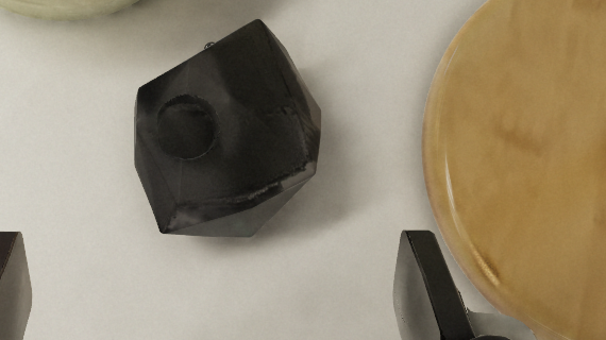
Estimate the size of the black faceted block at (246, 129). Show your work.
Real size ≈ 6.6 cm
Endpoints: (143, 189), (310, 93)
Size in the image = √((310 - 143)² + (189 - 93)²) = 193 px
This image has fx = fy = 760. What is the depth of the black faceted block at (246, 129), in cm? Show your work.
Distance from the camera = focal length × real size / size in the image = 760 × 6.6 / 193 = 26.0 cm
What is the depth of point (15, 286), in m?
0.16
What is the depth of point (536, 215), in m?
0.28
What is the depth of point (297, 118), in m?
0.25
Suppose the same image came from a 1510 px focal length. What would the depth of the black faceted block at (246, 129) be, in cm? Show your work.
Distance from the camera = focal length × real size / size in the image = 1510 × 6.6 / 193 = 51.6 cm
